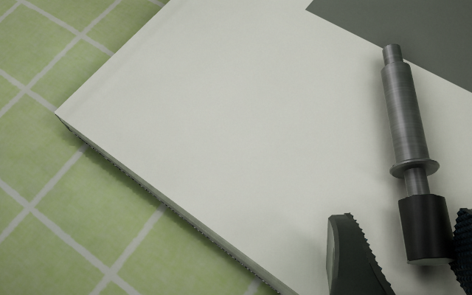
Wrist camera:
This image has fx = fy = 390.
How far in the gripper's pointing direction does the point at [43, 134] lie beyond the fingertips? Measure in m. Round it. approximately 0.07 meters
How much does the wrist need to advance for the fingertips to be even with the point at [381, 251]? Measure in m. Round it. approximately 0.01 meters
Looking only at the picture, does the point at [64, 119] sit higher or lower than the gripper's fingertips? higher
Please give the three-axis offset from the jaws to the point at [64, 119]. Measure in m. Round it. left by 0.12 meters / up by 0.02 meters / forward by 0.05 meters
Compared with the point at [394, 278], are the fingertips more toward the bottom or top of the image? top
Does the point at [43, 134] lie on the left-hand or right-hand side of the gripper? left
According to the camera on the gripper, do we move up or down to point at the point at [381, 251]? down
